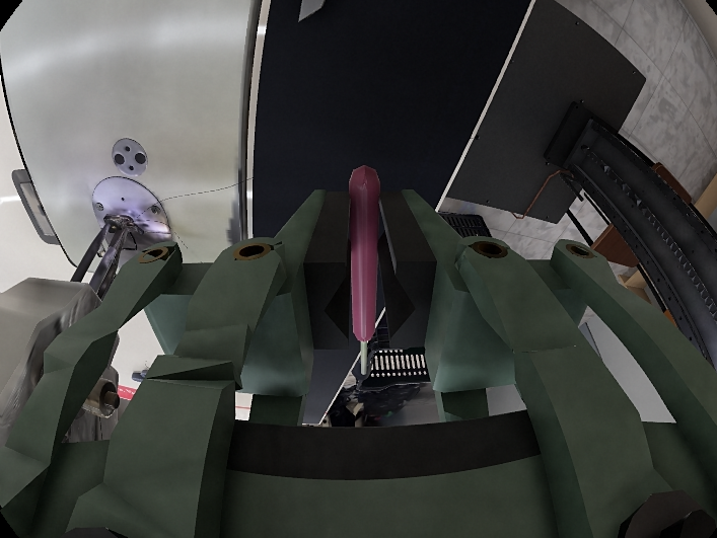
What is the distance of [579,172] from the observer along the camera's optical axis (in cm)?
52.3

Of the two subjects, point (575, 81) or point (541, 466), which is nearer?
point (541, 466)

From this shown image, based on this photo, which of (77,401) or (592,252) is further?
(592,252)

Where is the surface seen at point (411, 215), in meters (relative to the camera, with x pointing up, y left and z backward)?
(0.014, -0.013, -0.075)

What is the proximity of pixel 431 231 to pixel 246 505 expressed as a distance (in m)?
0.058

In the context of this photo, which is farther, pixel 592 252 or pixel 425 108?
pixel 425 108

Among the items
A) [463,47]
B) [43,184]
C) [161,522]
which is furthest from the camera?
[43,184]

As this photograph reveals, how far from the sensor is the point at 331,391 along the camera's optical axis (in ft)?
1.392

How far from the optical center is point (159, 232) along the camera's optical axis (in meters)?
0.174

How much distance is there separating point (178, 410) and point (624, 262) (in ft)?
4.191

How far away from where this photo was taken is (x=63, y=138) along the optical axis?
0.106 meters

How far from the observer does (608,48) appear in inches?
14.27

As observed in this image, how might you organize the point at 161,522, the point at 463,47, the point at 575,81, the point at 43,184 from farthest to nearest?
the point at 575,81 > the point at 43,184 > the point at 463,47 > the point at 161,522

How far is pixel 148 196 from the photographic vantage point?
0.150 metres

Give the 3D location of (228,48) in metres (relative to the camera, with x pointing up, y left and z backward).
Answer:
(0.097, 0.057, -0.098)

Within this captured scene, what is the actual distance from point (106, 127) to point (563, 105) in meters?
0.764

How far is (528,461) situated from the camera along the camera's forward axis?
19mm

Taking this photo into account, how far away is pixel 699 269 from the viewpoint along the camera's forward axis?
0.264m

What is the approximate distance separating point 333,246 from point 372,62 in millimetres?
101

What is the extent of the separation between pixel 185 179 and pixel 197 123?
0.037 metres

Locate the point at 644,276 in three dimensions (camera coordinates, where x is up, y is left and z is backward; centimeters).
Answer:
(-2.4, -110.6, -78.9)

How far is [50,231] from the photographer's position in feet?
0.507

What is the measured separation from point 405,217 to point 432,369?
0.123 feet
